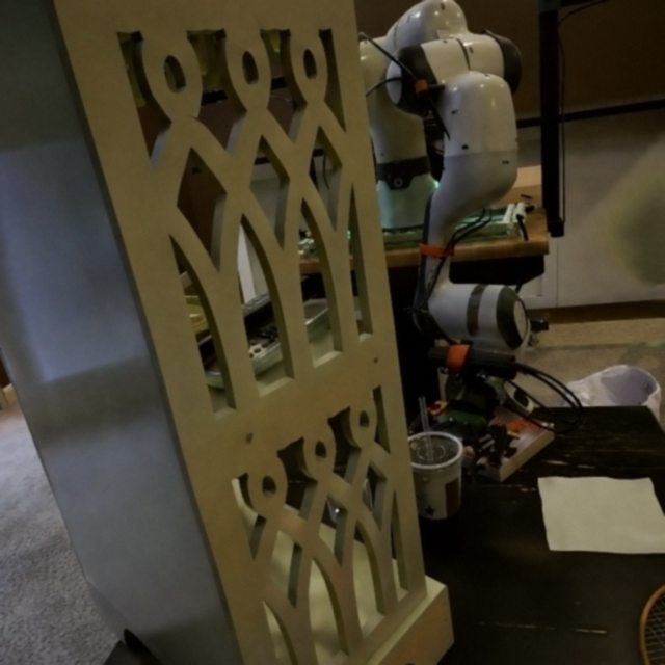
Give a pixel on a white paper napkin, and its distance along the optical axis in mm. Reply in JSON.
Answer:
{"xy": [601, 504], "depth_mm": 877}

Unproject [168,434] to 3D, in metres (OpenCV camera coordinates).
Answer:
(-0.117, 0.073, 0.410)

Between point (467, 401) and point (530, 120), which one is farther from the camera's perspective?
point (530, 120)

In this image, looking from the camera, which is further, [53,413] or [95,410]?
[53,413]

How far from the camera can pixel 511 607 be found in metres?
0.73

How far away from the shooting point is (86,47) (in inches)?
12.22

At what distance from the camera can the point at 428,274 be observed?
3.191 feet

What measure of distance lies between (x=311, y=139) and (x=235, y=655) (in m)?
0.42

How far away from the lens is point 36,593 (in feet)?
4.75

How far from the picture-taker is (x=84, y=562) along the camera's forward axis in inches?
28.99

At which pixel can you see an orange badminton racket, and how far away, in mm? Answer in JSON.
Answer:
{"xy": [641, 633], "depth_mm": 653}

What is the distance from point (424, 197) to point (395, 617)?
901 millimetres

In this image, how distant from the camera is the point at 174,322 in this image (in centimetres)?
37.2

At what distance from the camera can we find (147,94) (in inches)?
13.53

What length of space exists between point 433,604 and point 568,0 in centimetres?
127.2

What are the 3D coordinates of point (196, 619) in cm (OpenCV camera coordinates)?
(-12.1, 25.6, 50.9)

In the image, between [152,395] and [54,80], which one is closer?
[54,80]

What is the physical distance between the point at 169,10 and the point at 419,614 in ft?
2.00

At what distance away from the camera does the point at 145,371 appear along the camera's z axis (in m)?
0.40
